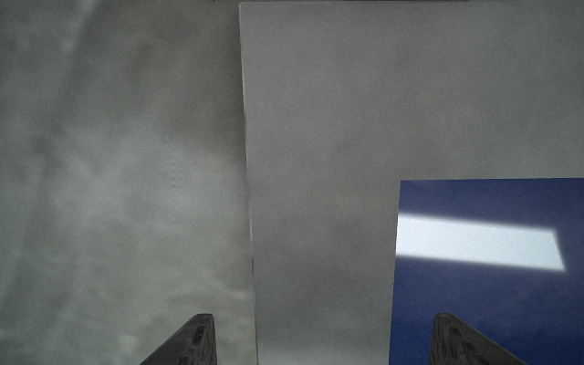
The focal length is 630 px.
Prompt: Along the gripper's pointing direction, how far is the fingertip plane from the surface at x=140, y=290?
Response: 27 mm.

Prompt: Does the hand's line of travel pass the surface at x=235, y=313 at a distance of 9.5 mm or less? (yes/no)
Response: No.

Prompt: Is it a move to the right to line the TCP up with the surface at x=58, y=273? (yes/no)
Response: No.

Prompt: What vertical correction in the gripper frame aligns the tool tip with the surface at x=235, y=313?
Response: 13 mm down.

